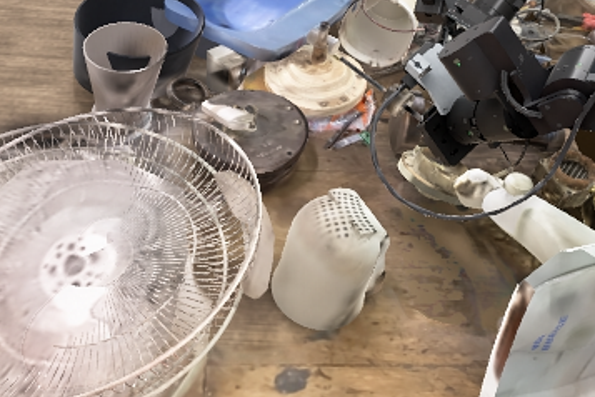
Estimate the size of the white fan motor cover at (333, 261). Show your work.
Physical size ~ 17.8 cm
Edge pixels: (310, 328), (358, 195)
Size in pixels = sqrt((358 - 310)**2 + (328 - 195)**2) = 141 px
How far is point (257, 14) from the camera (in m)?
1.105
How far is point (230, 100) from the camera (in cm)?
100.0
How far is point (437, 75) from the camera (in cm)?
76.3
